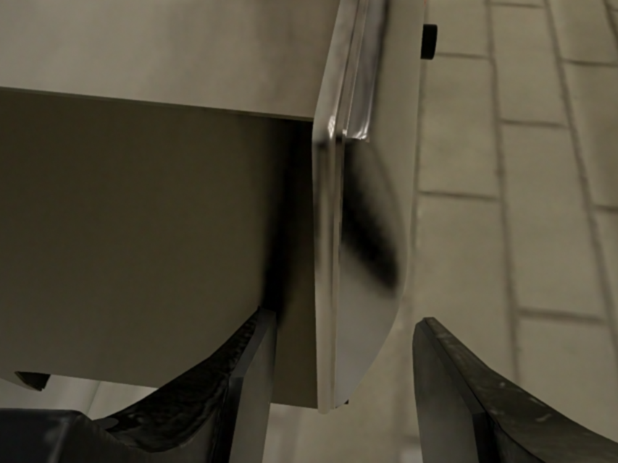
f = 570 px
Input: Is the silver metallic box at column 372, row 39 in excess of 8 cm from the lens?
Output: Yes.
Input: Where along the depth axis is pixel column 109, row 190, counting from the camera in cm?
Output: 12.2 cm.
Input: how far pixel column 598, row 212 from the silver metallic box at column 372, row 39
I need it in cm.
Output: 41.7 cm.
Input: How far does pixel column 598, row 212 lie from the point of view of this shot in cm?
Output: 47.2 cm.
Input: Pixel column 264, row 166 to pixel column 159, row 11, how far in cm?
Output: 4.5 cm.
